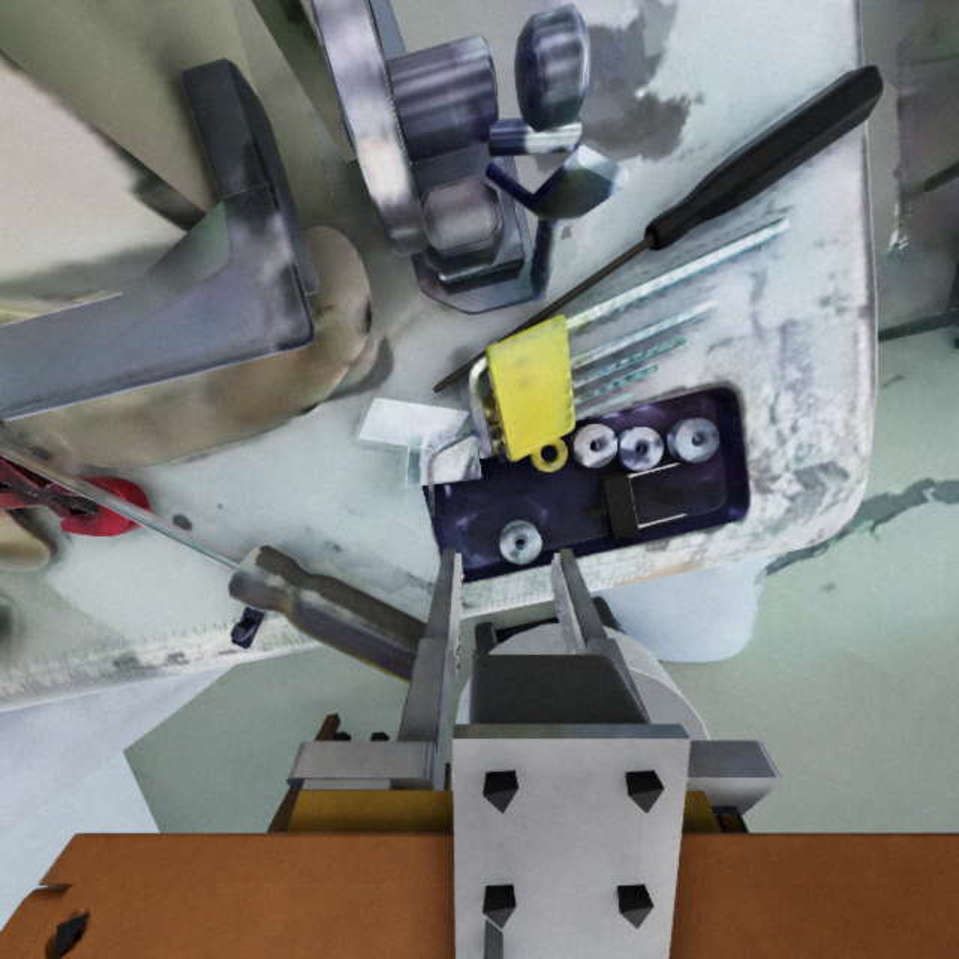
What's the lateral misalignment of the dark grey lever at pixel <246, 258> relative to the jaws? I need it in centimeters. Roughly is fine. It comes to 7 cm to the left.
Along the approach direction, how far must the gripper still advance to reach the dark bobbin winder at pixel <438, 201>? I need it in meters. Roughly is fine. Approx. 0.06 m.
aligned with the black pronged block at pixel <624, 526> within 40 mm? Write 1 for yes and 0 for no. 0
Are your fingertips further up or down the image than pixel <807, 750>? The fingertips are further up in the image.
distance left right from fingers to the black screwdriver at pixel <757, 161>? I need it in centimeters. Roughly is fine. From here, 10 cm to the right.
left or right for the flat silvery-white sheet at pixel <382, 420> Left, as far as I can tell.
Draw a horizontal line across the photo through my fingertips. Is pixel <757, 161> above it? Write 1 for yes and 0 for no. 1.
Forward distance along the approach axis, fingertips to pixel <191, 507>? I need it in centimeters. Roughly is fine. Around 5 cm to go.
